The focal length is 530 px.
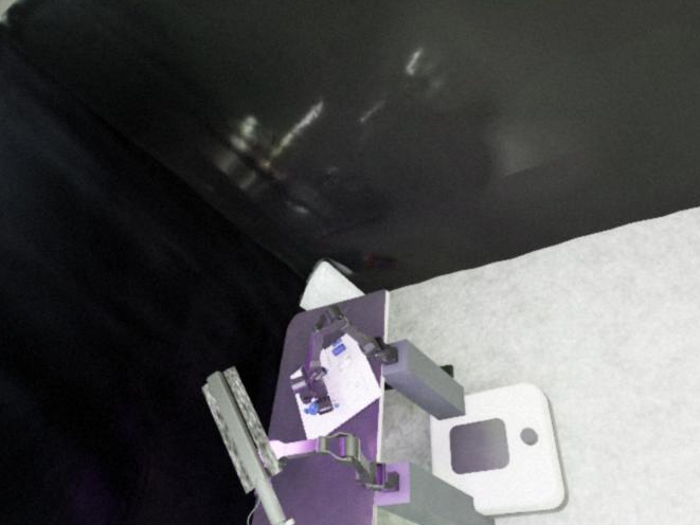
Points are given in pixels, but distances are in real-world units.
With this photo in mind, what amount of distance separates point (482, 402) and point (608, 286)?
2.848 ft

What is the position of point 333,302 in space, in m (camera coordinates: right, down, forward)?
(-0.102, 0.241, 3.184)

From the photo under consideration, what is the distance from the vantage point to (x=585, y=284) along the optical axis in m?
2.69

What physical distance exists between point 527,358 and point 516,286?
0.44 metres

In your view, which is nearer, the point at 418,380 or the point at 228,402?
the point at 228,402

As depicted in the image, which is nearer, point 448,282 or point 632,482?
point 632,482

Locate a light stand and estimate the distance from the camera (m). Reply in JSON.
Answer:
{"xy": [243, 457], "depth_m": 1.549}

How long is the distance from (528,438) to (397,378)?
0.60 meters

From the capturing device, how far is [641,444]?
2.17 metres

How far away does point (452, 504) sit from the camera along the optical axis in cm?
205.7

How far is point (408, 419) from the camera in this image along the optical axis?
9.428 ft

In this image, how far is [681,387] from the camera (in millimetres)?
2193

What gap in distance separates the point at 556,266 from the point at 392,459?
1358mm

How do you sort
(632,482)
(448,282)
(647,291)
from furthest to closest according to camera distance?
(448,282)
(647,291)
(632,482)

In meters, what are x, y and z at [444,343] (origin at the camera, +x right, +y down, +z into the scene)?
(0.536, 0.463, 3.004)

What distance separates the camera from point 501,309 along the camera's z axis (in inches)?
114.31

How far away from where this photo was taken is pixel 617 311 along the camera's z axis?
8.268ft

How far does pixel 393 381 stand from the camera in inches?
86.76
